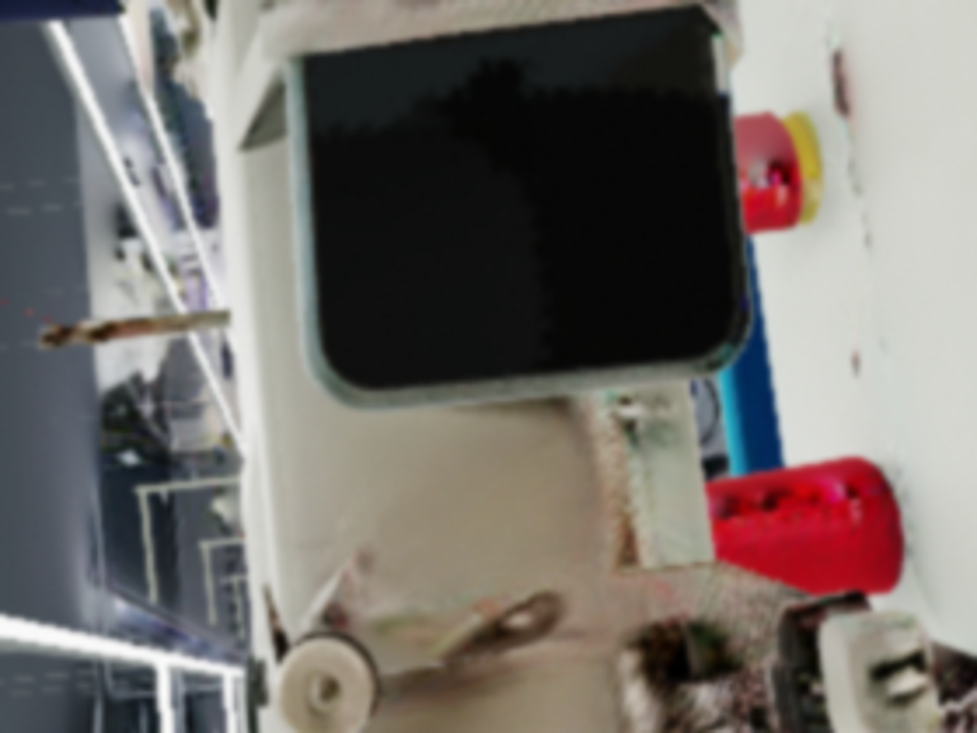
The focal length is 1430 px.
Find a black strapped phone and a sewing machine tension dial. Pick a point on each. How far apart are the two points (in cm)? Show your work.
Black strapped phone: pixel (493, 211), depth ≈ 22.4 cm
Sewing machine tension dial: pixel (326, 650), depth ≈ 21.7 cm
Gap across the image ≈ 7.3 cm
Depth gap = 22.4 − 21.7 = 0.7 cm
Distance = √(gap across the image² + depth gap²) = √(7.3² + 0.7²) = 7.3 cm
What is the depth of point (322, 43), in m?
0.222
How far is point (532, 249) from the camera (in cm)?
22.4
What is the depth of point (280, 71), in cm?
24.7
